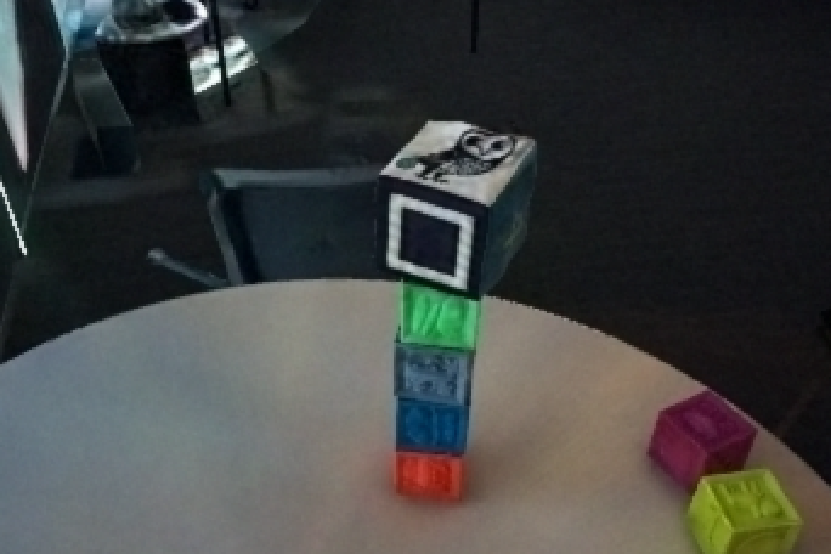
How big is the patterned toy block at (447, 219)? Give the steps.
True size ≈ 10.9 cm
Opposite edges: (432, 288), (470, 124)
Size in the image = √((470 − 432)² + (288 − 124)²) = 168 px
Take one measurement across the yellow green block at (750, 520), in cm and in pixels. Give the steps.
True size ≈ 8.2 cm
Opposite edges: (690, 528), (799, 514)
Size in the image = √((799 − 690)² + (528 − 514)²) = 110 px
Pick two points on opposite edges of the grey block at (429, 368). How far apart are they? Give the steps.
True size ≈ 5.7 cm
Opposite edges: (393, 360), (471, 379)
Size in the image = √((471 − 393)² + (379 − 360)²) = 80 px
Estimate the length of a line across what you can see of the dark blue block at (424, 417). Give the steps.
True size ≈ 5.5 cm
Opposite edges: (396, 417), (468, 417)
Size in the image = 468 − 396 = 72 px
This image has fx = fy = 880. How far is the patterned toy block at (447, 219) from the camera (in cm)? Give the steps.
Depth = focal length × true size / size in the image = 880 × 10.9 / 168 = 57.1 cm
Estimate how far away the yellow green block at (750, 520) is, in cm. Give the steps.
Depth = focal length × true size / size in the image = 880 × 8.2 / 110 = 65.6 cm
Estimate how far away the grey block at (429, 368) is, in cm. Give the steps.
Depth = focal length × true size / size in the image = 880 × 5.7 / 80 = 62.7 cm
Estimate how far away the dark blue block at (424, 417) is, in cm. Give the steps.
Depth = focal length × true size / size in the image = 880 × 5.5 / 72 = 67.2 cm
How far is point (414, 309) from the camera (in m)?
0.615
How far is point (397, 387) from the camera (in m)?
0.661
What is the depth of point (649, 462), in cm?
74.9
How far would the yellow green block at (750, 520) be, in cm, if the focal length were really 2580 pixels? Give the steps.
Depth = focal length × true size / size in the image = 2580 × 8.2 / 110 = 192.3 cm
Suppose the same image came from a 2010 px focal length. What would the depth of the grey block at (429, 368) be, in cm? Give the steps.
Depth = focal length × true size / size in the image = 2010 × 5.7 / 80 = 143.2 cm
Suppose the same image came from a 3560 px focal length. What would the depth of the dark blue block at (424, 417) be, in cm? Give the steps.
Depth = focal length × true size / size in the image = 3560 × 5.5 / 72 = 271.9 cm
